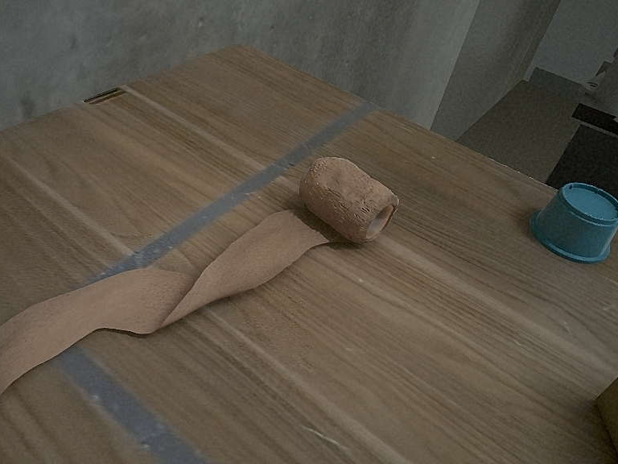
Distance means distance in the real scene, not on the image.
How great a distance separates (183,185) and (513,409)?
329 millimetres

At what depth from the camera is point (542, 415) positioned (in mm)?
372

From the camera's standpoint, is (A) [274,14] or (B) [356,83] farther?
(B) [356,83]

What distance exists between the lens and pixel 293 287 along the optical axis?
418 mm

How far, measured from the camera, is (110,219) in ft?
1.433

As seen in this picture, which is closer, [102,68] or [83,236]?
[83,236]

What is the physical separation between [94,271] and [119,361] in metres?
0.086

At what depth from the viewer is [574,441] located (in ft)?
1.187

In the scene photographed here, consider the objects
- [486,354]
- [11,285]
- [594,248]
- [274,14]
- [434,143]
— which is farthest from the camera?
[274,14]

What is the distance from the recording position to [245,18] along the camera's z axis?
2.437ft

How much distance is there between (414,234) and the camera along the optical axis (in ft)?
1.620

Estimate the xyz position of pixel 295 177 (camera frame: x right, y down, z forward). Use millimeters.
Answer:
(-14, -55, 527)

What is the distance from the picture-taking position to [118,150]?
0.510 m

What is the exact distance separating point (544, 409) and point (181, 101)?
471mm

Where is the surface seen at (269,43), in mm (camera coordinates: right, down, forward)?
(-62, -297, 822)

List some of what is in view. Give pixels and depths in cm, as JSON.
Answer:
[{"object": "tan arm wrap", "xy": [47, 325], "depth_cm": 33.8}, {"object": "blue cup", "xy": [576, 236], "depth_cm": 49.4}]

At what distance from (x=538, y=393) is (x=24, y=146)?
492 mm

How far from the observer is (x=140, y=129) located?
1.781 feet
